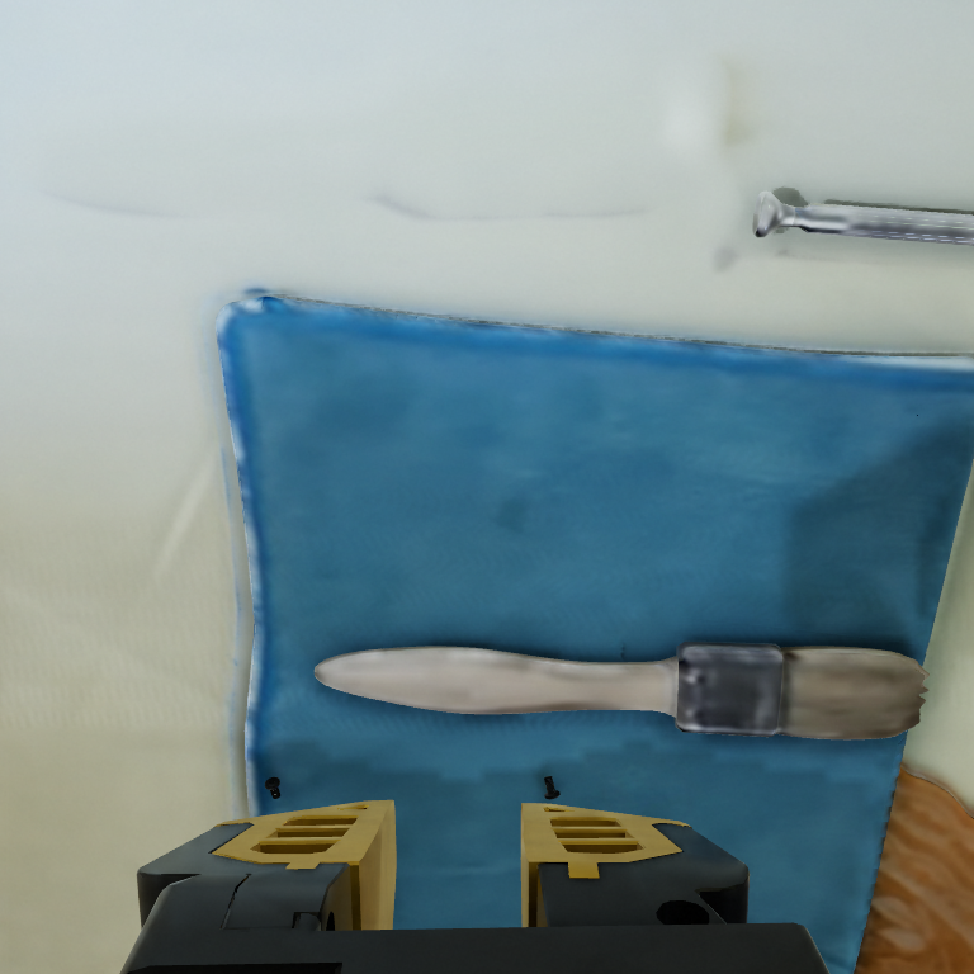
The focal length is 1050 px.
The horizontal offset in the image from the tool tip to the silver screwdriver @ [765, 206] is 70mm to the right.
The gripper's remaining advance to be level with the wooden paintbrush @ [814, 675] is 84mm.
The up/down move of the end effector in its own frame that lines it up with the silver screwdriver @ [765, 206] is 118mm up.
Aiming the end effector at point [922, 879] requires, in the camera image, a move down.
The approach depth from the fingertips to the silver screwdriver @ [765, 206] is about 78mm.
